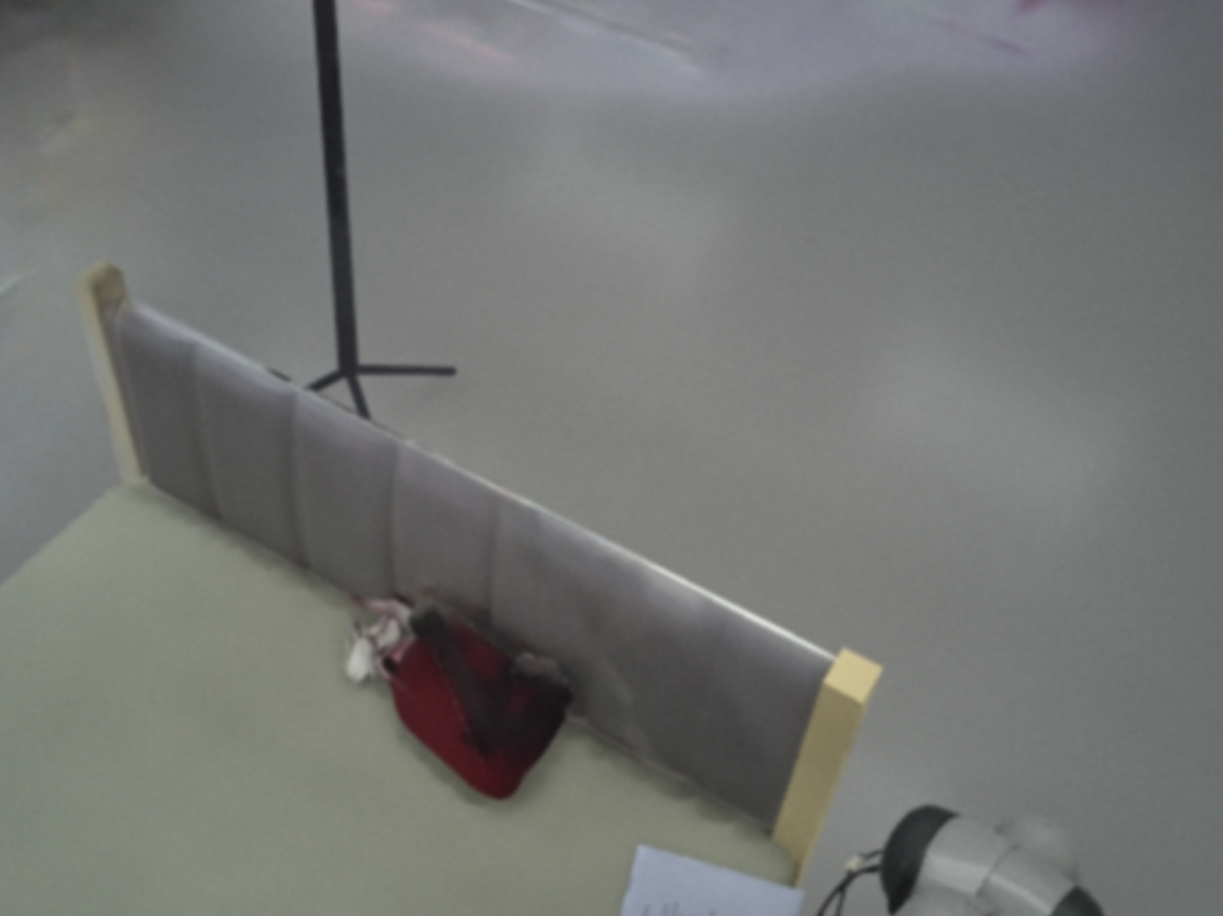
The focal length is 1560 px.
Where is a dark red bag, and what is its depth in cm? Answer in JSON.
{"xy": [508, 698], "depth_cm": 204.0}
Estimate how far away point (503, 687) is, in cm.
204.0
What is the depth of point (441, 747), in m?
2.052
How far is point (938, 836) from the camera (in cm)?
148.3
